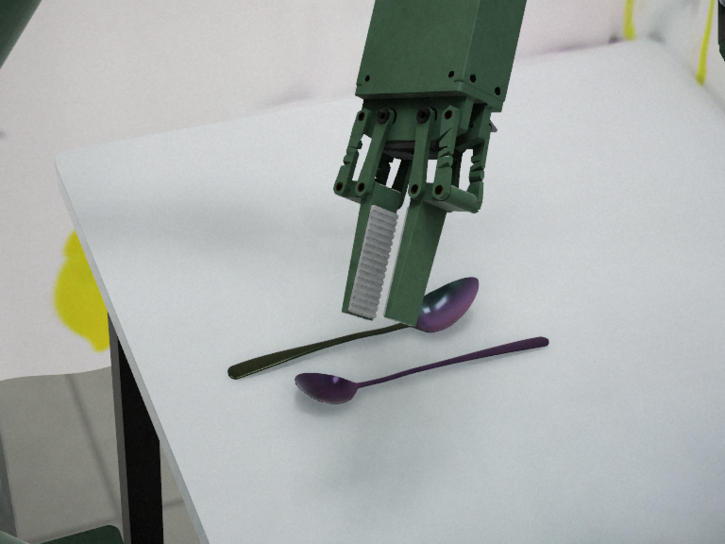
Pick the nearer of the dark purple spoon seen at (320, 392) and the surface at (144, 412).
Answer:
dark purple spoon seen at (320, 392)
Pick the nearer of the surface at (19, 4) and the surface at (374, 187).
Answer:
surface at (19, 4)
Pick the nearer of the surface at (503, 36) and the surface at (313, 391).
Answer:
surface at (503, 36)
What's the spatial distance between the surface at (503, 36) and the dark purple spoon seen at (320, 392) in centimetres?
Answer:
31
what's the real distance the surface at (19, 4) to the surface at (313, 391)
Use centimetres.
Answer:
74
